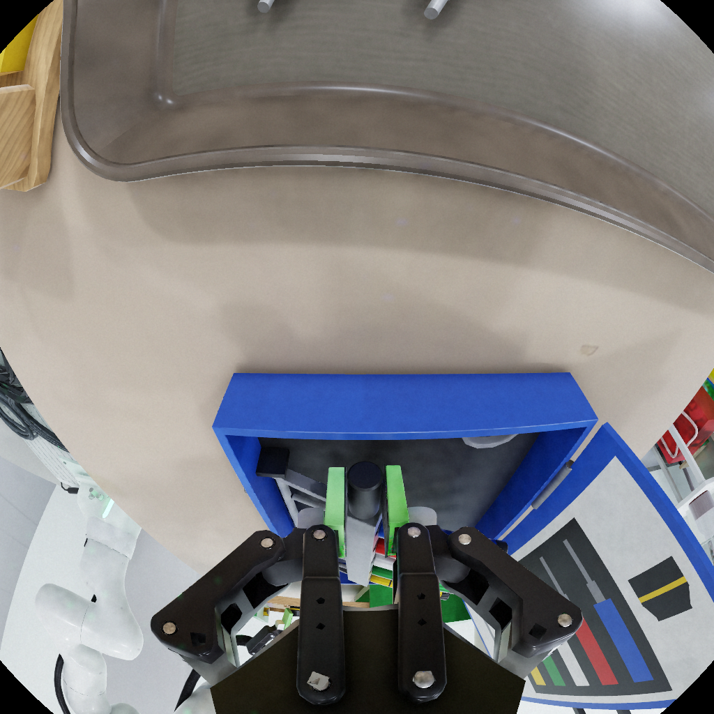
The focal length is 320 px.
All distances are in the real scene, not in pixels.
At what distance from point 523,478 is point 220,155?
234mm

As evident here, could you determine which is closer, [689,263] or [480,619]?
[689,263]

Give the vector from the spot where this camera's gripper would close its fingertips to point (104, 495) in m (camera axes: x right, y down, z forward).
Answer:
(-0.581, 0.255, 0.381)

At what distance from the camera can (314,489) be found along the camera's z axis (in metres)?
0.165

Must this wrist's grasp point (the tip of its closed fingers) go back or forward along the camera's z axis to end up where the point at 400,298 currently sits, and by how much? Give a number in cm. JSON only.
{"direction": "back", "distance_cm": 2.1}

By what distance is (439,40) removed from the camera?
0.207ft

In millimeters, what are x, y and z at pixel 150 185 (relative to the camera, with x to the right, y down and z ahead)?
(-80, -67, 95)

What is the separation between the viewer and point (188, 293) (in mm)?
126

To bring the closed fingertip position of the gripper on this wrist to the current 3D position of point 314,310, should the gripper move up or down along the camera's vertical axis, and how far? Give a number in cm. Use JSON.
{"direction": "up", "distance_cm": 8.0}

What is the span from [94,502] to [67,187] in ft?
2.475

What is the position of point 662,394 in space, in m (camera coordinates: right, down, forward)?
(0.235, 0.029, 0.169)

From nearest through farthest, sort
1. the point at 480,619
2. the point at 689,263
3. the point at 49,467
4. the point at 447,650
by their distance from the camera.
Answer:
the point at 447,650 → the point at 689,263 → the point at 480,619 → the point at 49,467

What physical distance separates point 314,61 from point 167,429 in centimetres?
21.6

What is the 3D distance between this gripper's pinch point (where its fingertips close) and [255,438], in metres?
0.066

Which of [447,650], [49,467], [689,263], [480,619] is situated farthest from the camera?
[49,467]

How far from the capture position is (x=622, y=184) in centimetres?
7.5

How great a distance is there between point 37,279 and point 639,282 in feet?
1.062

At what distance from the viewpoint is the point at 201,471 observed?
22.1 cm

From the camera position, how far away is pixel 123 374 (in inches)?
6.21

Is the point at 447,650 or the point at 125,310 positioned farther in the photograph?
the point at 125,310

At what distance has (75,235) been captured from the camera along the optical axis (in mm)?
103

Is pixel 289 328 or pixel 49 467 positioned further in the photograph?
pixel 49 467

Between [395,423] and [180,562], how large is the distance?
190.8 centimetres

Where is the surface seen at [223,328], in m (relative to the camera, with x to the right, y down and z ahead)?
(-0.061, -0.013, 0.138)

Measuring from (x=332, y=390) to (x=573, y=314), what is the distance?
121 millimetres

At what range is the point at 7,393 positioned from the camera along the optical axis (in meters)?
0.356

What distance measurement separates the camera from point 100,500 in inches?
20.36
